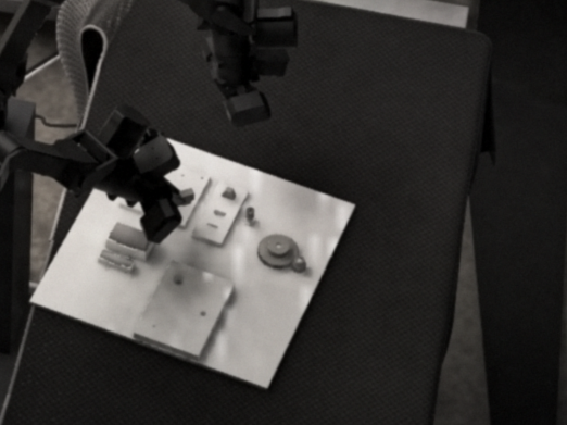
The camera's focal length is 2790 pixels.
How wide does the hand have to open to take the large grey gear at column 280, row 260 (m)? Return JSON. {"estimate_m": 0.06}
